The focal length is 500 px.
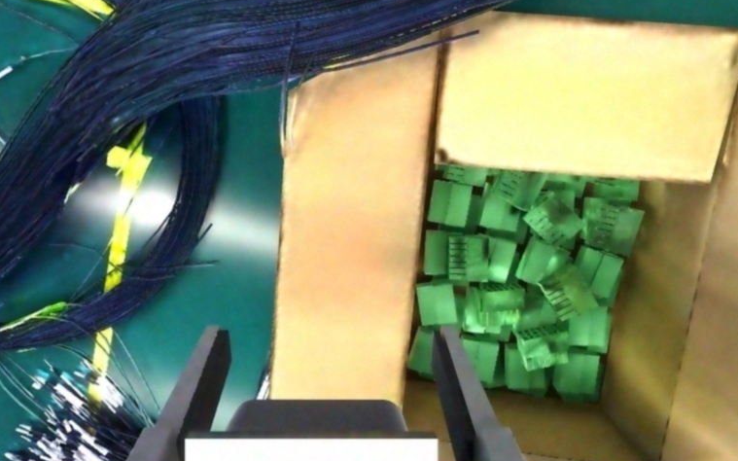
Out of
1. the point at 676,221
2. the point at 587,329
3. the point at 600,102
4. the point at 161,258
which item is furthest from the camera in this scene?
the point at 161,258

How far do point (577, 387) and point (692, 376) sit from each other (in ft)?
0.23

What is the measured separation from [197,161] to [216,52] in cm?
10.6

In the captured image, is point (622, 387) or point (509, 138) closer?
point (509, 138)

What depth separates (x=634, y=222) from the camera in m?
0.28

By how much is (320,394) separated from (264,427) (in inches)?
7.92

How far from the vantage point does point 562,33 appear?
0.761ft

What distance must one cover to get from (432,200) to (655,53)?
12.6cm

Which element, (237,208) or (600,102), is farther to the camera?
(237,208)

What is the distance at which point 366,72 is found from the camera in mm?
230

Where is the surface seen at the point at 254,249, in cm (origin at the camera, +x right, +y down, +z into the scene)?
(-7.6, 1.3, 32.5)

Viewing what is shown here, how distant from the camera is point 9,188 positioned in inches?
11.52

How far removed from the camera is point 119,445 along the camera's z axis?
34.0 cm

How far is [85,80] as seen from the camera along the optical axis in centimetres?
24.7

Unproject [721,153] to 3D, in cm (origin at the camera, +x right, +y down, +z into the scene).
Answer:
(16.1, -3.5, 23.9)

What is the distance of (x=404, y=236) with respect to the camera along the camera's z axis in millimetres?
247

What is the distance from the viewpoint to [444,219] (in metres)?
0.29
